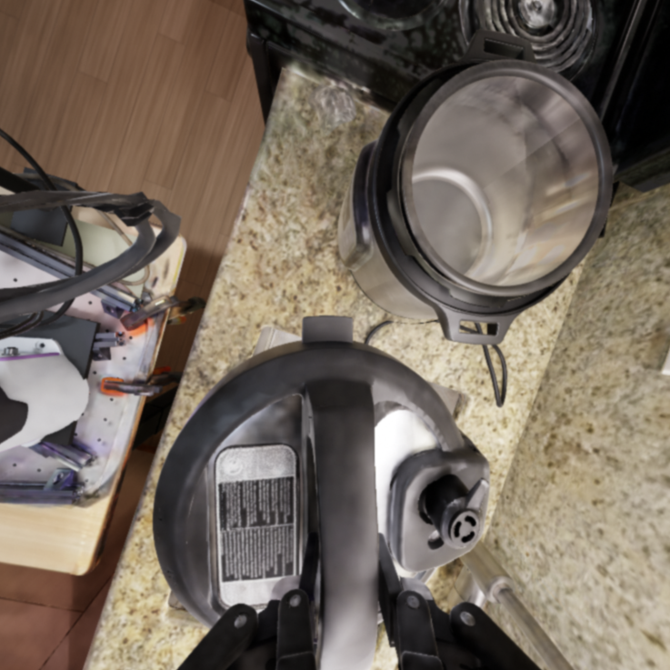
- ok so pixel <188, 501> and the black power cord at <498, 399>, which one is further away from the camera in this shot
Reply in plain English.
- The black power cord at <498, 399> is further.
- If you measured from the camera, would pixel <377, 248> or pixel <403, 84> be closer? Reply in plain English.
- Pixel <377, 248>.
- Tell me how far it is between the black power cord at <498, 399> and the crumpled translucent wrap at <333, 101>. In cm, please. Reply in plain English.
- That's roughly 52.6 centimeters.
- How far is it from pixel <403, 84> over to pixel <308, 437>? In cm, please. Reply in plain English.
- Somewhere around 48.9 centimeters.
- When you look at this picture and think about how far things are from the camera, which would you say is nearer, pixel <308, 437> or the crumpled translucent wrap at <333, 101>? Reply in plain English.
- Pixel <308, 437> is nearer the lens.
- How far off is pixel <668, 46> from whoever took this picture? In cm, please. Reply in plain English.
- 38.3 centimeters.
